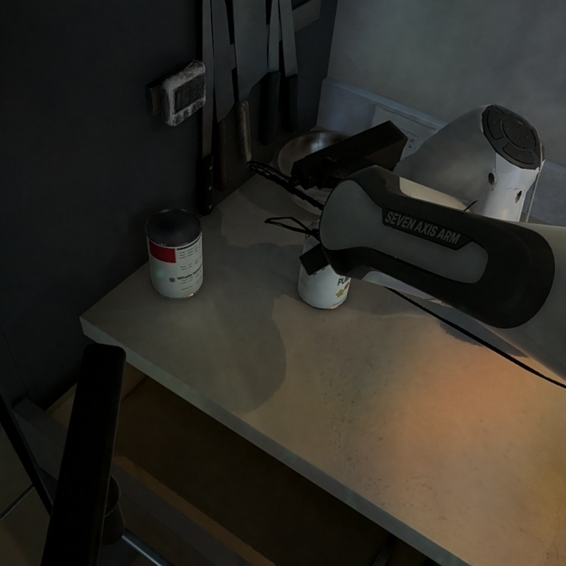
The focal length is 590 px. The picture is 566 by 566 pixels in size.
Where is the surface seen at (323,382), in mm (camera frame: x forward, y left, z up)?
(777, -53, -130)

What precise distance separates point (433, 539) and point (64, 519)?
17.03 inches

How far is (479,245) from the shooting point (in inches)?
14.16

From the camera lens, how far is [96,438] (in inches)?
16.14

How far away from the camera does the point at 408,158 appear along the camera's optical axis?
604mm

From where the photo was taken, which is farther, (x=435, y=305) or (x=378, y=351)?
(x=435, y=305)

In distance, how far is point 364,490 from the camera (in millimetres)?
680

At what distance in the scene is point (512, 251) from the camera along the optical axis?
1.107ft

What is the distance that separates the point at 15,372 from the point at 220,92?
0.467 m

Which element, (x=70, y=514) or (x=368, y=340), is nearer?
(x=70, y=514)

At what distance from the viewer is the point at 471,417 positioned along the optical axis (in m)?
0.758

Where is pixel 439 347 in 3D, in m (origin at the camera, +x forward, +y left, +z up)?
(0.832, -0.220, -0.091)

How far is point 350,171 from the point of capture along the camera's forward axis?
2.121 ft

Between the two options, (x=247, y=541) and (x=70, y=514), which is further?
(x=247, y=541)

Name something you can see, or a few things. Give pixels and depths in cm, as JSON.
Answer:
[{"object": "knife", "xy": [205, 32], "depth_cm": 74.9}, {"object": "tomato can", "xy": [167, 237], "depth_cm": 78.9}, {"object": "cleaver", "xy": [248, 18], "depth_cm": 81.4}]

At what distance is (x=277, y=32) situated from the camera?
2.931 feet

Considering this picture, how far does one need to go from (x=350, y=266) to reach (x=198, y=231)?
1.193 feet

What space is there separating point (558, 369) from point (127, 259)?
25.45 inches
